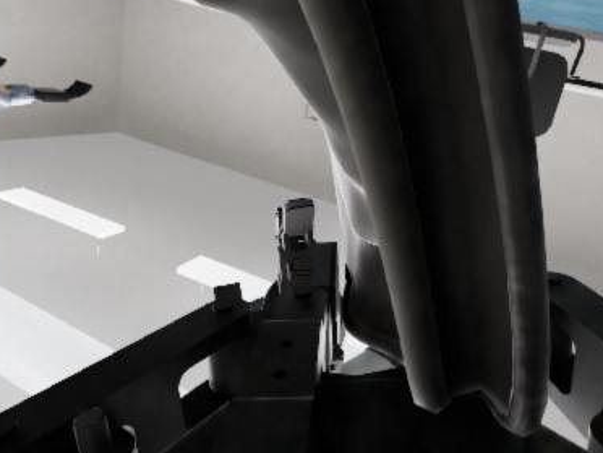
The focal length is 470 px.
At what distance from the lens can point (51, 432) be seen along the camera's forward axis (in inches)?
3.06

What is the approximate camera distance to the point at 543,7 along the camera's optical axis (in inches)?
22.12

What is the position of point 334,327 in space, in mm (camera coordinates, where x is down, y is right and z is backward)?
(27, 9, -127)

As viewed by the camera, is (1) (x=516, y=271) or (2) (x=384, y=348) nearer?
(1) (x=516, y=271)

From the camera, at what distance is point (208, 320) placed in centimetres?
10.8

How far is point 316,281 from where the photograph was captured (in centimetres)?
12.7

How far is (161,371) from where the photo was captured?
9.3 cm

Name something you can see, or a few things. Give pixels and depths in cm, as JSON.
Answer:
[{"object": "dark backpack", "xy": [423, 83], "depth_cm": 3.0}]

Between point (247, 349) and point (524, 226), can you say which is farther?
point (247, 349)

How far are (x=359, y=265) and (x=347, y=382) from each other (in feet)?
0.089

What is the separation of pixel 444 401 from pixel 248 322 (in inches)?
2.78

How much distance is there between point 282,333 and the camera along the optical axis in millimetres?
91

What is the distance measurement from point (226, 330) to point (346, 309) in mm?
39

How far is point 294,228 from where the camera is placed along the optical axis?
36.1 cm

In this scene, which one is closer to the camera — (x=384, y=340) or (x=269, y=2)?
(x=269, y=2)

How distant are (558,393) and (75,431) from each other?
0.099 meters

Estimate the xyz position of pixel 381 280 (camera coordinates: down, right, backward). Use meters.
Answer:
(0.011, 0.017, -0.098)

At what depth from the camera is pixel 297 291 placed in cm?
11.6
